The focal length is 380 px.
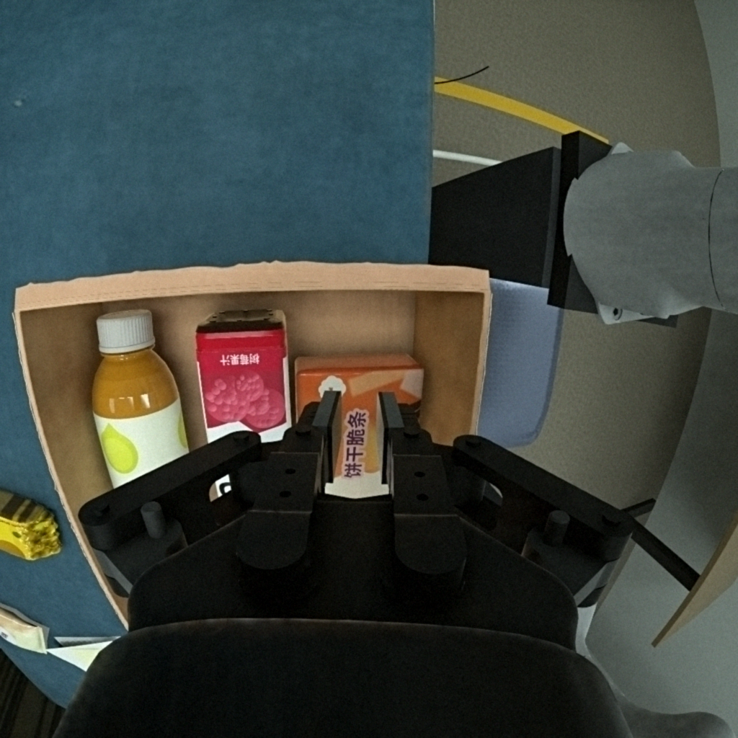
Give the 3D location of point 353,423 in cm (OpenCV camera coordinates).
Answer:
(-1.1, 3.9, 27.4)

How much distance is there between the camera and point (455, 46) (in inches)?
33.10

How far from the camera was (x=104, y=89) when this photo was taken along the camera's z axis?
19.4 centimetres

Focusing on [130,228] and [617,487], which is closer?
[130,228]

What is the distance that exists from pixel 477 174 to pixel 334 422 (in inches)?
17.18

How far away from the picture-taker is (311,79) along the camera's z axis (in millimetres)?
233

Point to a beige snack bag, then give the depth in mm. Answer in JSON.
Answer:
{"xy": [32, 633], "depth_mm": 300}

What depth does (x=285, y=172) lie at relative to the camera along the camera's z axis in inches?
9.96

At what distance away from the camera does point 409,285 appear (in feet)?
0.601

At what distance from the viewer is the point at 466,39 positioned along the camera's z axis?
83.7cm

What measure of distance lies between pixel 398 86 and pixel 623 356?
4.827 feet

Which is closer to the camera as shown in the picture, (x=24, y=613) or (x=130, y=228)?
(x=130, y=228)

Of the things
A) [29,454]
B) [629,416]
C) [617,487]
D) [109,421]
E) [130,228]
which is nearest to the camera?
[109,421]

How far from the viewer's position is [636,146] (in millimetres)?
1056

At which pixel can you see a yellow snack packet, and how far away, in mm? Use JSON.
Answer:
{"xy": [30, 522], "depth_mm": 249}

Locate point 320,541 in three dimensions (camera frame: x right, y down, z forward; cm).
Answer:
(-1.0, 3.4, 7.0)

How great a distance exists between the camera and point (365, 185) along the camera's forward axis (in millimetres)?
268

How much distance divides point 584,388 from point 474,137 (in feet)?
3.198

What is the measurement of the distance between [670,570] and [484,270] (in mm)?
1946

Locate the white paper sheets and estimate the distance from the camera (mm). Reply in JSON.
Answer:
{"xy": [96, 641], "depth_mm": 344}
